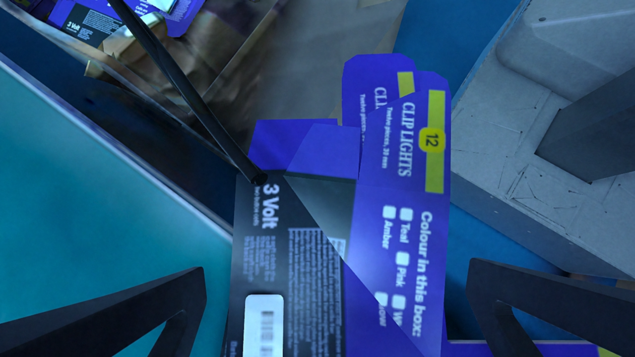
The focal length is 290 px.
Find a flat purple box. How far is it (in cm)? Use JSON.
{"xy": [403, 211], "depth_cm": 10.8}
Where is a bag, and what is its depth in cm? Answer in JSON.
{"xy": [179, 74], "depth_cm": 8.7}
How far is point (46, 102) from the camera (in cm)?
14.1
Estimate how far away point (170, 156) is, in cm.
94.2
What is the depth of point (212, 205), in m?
0.899
